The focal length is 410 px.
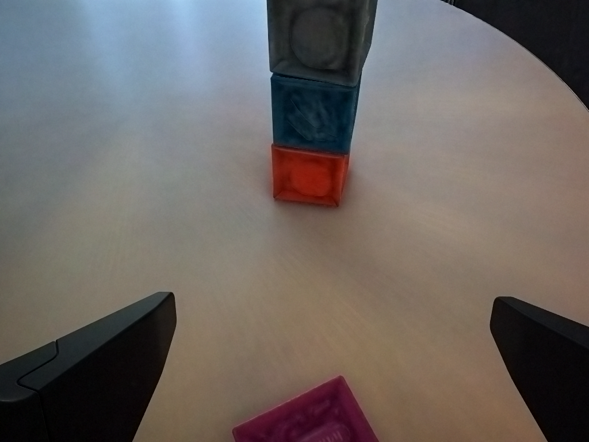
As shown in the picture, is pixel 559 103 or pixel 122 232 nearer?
pixel 122 232

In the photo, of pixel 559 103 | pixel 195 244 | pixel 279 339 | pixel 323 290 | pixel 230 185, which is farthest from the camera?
pixel 559 103

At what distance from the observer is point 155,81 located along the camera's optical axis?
45.7cm

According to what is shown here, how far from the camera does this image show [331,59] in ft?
0.776

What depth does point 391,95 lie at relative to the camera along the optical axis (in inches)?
17.19

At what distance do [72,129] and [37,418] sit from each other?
401 millimetres

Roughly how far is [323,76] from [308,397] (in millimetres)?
178

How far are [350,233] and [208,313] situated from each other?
120mm

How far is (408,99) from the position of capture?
43.2 cm

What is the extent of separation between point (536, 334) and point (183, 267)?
241 millimetres

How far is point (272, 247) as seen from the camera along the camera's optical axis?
0.304 meters

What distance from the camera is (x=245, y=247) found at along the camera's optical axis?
30.4 centimetres

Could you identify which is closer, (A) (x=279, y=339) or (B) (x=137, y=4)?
(A) (x=279, y=339)

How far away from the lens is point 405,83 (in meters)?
0.452

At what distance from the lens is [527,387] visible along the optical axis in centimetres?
9.5

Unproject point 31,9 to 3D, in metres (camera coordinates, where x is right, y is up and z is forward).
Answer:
(-0.375, 0.302, 0.586)

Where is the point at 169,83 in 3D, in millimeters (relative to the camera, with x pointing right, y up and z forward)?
(-139, 153, 455)

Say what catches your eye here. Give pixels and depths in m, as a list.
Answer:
- dark blue block (314,113): 0.268 m
- red orange block (306,184): 0.319 m
